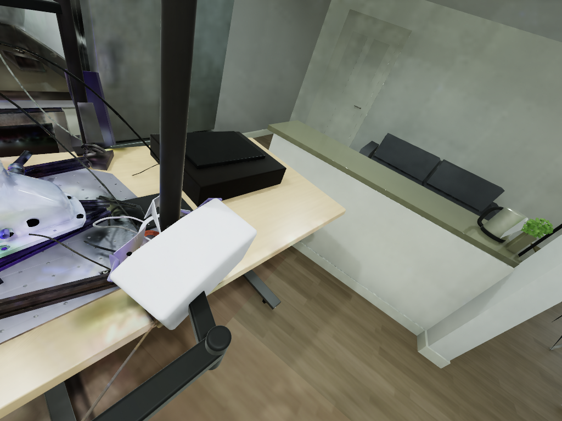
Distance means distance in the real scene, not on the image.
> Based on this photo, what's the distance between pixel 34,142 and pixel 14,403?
Approx. 128.3 cm.
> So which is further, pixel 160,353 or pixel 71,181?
Pixel 160,353.
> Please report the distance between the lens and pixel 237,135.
Approx. 108.4 cm.
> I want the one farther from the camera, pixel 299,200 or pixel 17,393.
Pixel 299,200.
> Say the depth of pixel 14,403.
Approx. 34.3 cm.
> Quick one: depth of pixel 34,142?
Approx. 111.5 cm.
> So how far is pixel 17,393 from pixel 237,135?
Approx. 99.5 cm.
